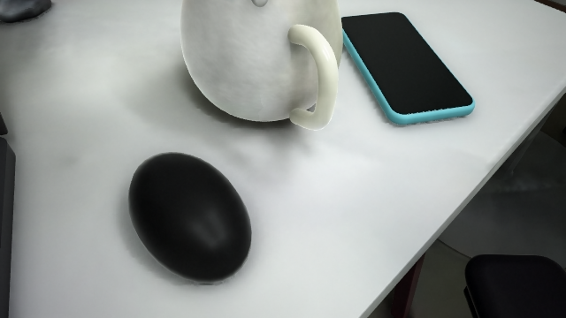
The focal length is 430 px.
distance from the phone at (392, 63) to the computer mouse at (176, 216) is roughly twenty-two centimetres
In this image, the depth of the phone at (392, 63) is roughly thirty-six centimetres.
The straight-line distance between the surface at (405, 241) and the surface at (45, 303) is twenty centimetres.
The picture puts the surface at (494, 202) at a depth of one hundred seventeen centimetres.
